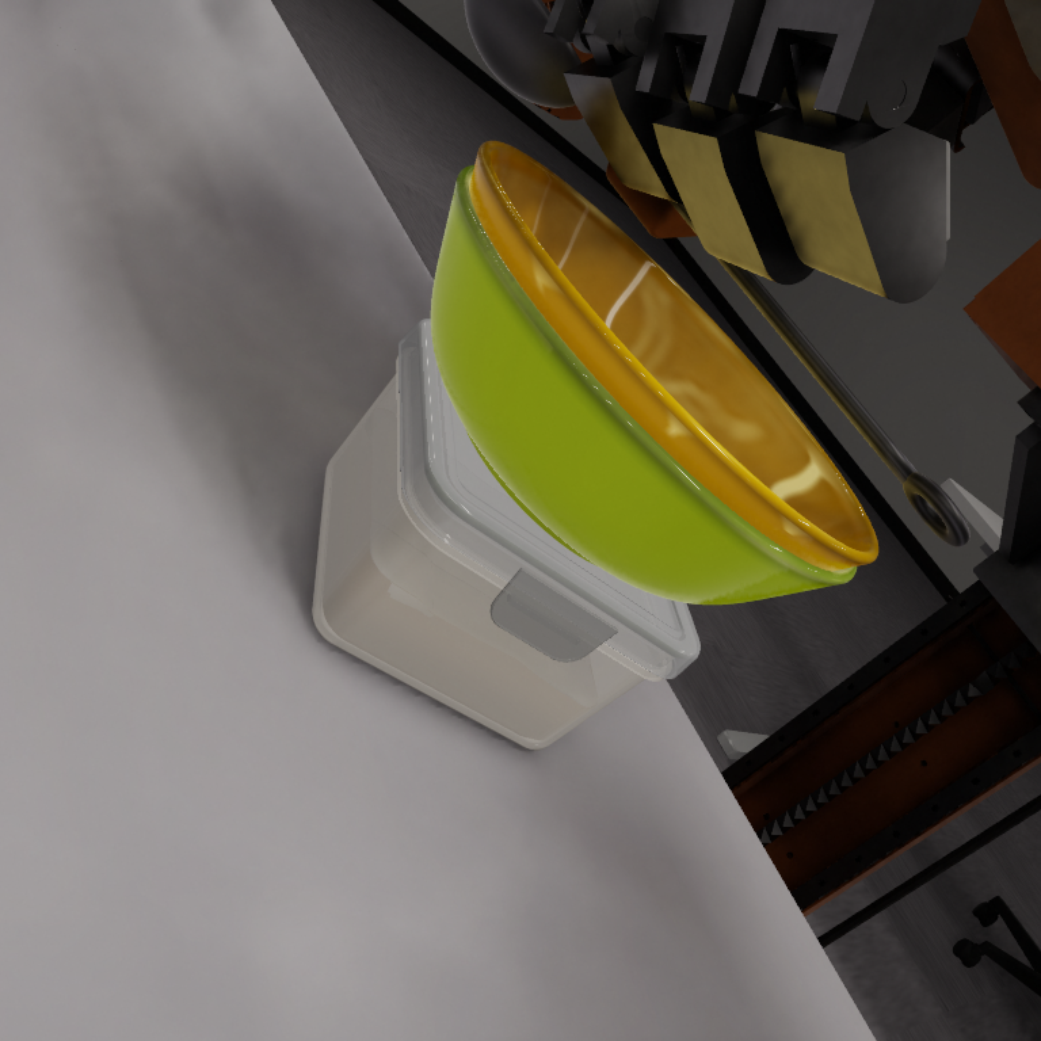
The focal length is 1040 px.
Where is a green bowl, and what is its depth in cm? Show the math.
Location: (644, 545)
Opposite edges: (435, 272), (749, 601)
Size in the image = √((749 - 435)² + (601 - 272)²) = 455 px
Actual size ≈ 11.0 cm
Depth = focal length · actual size / size in the image = 1040 · 11.0 / 455 = 25.1 cm
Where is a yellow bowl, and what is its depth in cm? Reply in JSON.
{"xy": [732, 431], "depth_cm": 34.2}
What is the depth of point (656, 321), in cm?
34.8
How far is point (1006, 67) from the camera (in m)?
0.303
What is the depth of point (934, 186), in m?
0.196
